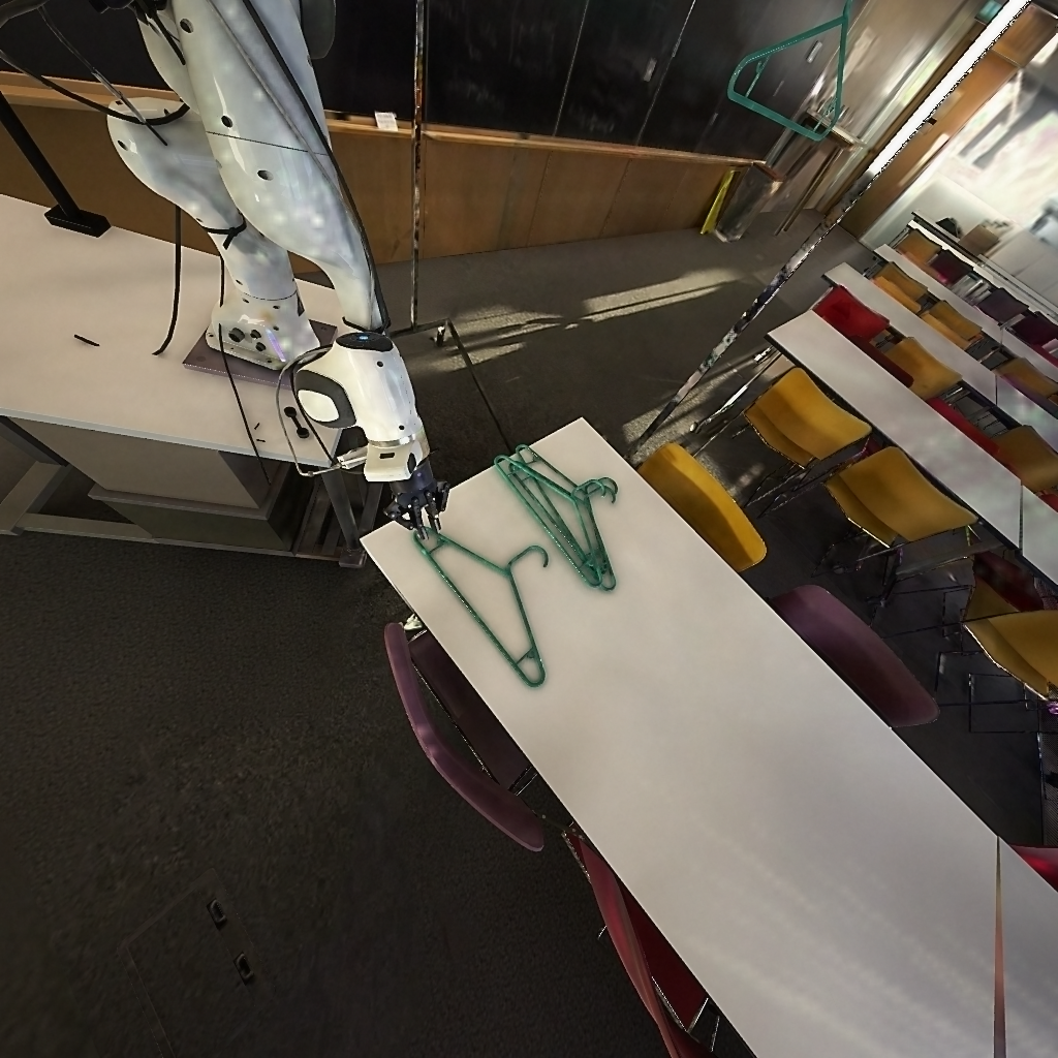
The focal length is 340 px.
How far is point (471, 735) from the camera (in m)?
0.909
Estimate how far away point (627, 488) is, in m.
1.008
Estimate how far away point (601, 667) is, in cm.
74.3
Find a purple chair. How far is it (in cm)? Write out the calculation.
Location: (506, 813)
Opposite edges: (384, 637), (543, 845)
Size in pixels = √((543 − 384)² + (845 − 637)²) = 262 px
Real size ≈ 45.0 cm
Depth = focal length × real size ÷ size in pixels = 340 × 45.0 ÷ 262 = 58.4 cm
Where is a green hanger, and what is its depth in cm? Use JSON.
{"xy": [506, 654], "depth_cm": 68.9}
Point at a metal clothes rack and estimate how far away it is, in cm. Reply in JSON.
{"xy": [823, 227], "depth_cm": 69.8}
